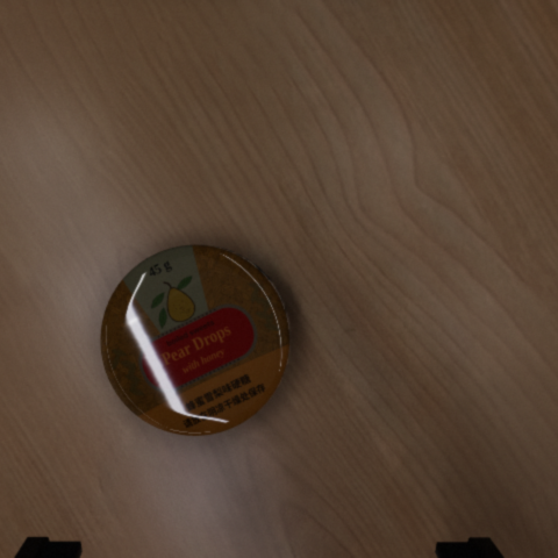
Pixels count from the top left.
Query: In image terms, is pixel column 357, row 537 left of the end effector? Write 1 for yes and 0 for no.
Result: 0
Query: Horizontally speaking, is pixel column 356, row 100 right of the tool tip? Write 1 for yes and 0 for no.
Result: 1
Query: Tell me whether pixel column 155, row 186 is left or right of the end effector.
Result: left
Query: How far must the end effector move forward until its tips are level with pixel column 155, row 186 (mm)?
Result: 98 mm
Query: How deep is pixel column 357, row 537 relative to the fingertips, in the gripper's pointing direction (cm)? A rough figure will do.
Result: 5 cm
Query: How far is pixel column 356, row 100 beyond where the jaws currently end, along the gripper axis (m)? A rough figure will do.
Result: 0.11 m
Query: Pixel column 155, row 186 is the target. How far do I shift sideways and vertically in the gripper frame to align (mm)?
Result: left by 41 mm, then up by 77 mm
